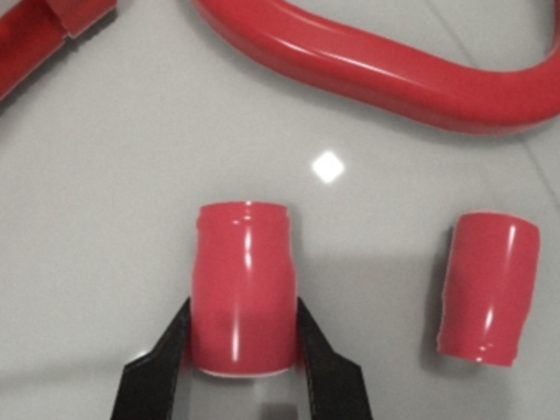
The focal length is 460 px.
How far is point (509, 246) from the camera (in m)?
0.111
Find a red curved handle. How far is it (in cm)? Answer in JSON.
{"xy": [337, 56], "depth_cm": 12.5}
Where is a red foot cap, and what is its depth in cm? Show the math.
Position in the image: (237, 296)
Edge pixels: (243, 201), (243, 376)
Span in the image = 376 − 201 = 175 px
True span ≈ 4.1 cm
Distance = focal length × true span / span in the image = 460 × 4.1 / 175 = 10.8 cm
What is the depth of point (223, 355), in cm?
10.5
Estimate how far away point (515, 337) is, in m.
0.111
